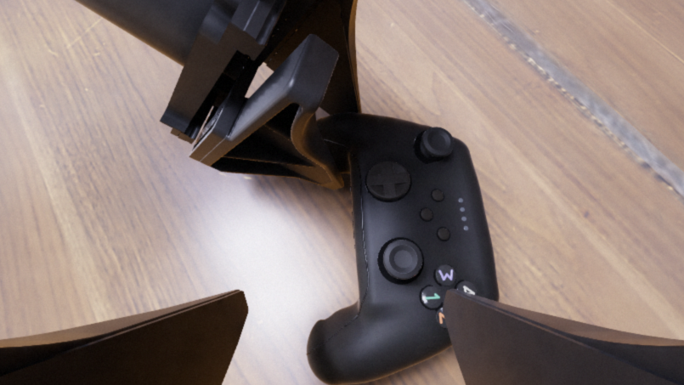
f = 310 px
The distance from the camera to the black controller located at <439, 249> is 6.0 inches.
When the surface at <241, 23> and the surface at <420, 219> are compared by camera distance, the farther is the surface at <420, 219>.
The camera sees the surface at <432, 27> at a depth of 10.4 inches.
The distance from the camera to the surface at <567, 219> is 8.0 inches.
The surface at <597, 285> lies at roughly 7.4 inches from the camera.
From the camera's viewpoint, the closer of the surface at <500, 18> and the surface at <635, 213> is the surface at <635, 213>.
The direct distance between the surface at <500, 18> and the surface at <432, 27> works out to 2.4 inches.
